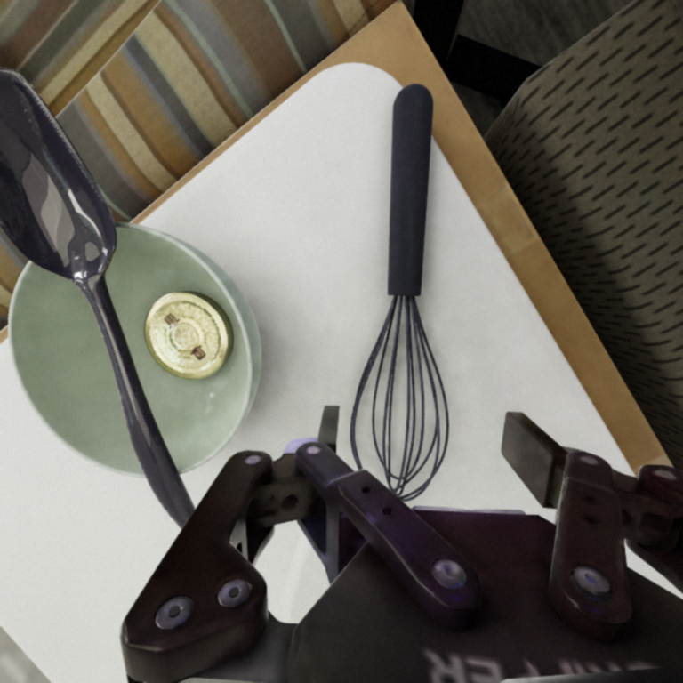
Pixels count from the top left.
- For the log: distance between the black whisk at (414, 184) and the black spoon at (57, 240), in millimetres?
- Somewhere around 195 mm.
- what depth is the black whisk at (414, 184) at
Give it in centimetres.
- Looks like 19.8 cm.
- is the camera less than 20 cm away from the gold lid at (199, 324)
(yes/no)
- No.
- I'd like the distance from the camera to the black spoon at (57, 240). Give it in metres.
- Roughly 0.174 m.
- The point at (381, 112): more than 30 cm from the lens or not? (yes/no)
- No.
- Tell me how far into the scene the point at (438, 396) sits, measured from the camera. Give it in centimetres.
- The camera is 24.8 cm from the point at (438, 396).
